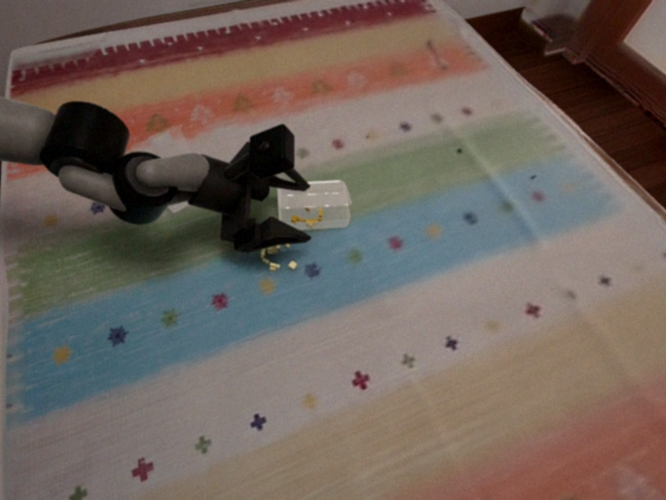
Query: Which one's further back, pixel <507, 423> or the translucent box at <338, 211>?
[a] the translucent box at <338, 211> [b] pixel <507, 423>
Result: [a] the translucent box at <338, 211>
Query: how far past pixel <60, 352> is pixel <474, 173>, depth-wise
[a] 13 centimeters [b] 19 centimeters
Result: [b] 19 centimeters
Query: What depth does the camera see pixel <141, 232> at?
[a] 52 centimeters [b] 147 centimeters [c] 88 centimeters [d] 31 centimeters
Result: [a] 52 centimeters
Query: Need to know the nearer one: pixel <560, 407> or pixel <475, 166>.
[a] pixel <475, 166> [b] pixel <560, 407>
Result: [b] pixel <560, 407>
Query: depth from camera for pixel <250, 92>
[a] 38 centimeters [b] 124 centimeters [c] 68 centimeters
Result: [c] 68 centimeters
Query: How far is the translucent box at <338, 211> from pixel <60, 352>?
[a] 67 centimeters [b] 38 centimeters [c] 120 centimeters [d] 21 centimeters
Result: [b] 38 centimeters
